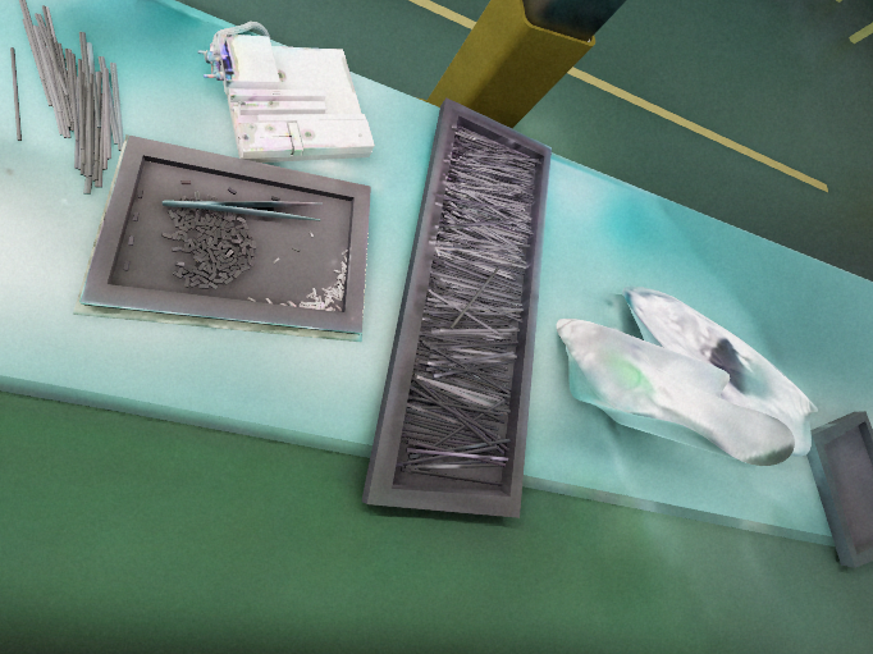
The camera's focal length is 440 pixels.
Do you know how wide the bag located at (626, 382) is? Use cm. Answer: 9.3 cm.
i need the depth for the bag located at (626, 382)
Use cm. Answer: 44.6 cm.
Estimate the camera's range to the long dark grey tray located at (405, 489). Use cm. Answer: 40.6 cm.
